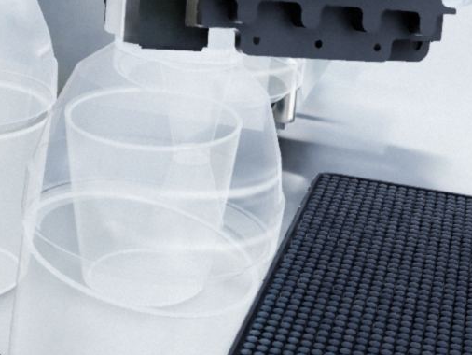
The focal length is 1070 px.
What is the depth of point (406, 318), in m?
0.543
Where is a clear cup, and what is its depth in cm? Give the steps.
Location: (192, 193)
Edge pixels: (36, 146), (281, 189)
Size in the image = sqrt((281 - 36)^2 + (189 - 146)^2) = 249 px
Actual size: about 8.6 cm
Distance from the camera = focal length * actual size / size in the image = 1070 * 8.6 / 249 = 37.0 cm
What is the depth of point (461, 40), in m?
1.107
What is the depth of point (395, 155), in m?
0.782
